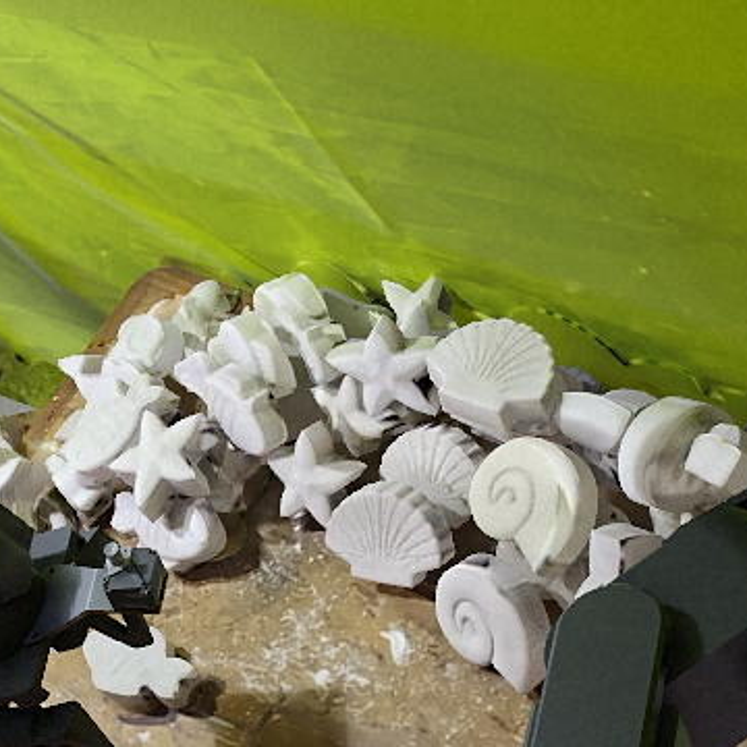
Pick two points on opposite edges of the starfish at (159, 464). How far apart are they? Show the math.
Actual size: about 6.3 cm
Edges: (129, 485), (215, 428)
Apparent size = sqrt((215 - 129)^2 + (485 - 428)^2) = 103 px
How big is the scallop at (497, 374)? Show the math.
Actual size: about 6.6 cm
Edges: (438, 393), (553, 358)
Apparent size = sqrt((553 - 438)^2 + (393 - 358)^2) = 120 px
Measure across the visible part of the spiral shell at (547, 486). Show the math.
Actual size: about 6.2 cm
Edges: (504, 541), (574, 454)
Apparent size = sqrt((574 - 504)^2 + (541 - 454)^2) = 112 px
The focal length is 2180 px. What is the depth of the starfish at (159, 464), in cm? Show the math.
Depth = focal length * actual size / apparent size = 2180 * 6.3 / 103 = 133.3 cm
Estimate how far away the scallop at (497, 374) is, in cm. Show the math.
Depth = focal length * actual size / apparent size = 2180 * 6.6 / 120 = 119.9 cm
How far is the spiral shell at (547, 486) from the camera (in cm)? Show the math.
Depth = focal length * actual size / apparent size = 2180 * 6.2 / 112 = 120.7 cm
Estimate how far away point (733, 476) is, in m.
1.099
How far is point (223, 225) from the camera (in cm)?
141.6
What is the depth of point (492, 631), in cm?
117.8
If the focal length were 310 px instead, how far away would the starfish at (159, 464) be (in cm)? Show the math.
Depth = focal length * actual size / apparent size = 310 * 6.3 / 103 = 19.0 cm
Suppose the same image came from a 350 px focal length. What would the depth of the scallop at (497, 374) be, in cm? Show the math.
Depth = focal length * actual size / apparent size = 350 * 6.6 / 120 = 19.2 cm
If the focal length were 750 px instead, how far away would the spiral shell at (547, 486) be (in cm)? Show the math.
Depth = focal length * actual size / apparent size = 750 * 6.2 / 112 = 41.5 cm
